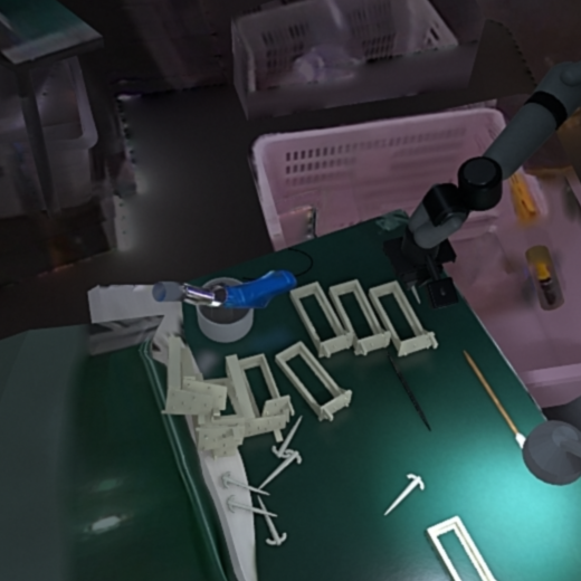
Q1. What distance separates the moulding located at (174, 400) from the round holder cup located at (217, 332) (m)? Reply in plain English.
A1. Around 0.19 metres.

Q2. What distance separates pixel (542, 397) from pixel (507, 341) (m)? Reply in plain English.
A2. Around 0.21 metres.

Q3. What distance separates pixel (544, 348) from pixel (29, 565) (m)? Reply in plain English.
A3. Around 1.32 metres.

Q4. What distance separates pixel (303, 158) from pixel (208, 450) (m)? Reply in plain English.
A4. Around 0.85 metres.

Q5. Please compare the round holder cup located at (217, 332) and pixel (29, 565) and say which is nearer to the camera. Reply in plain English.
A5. Going with pixel (29, 565).

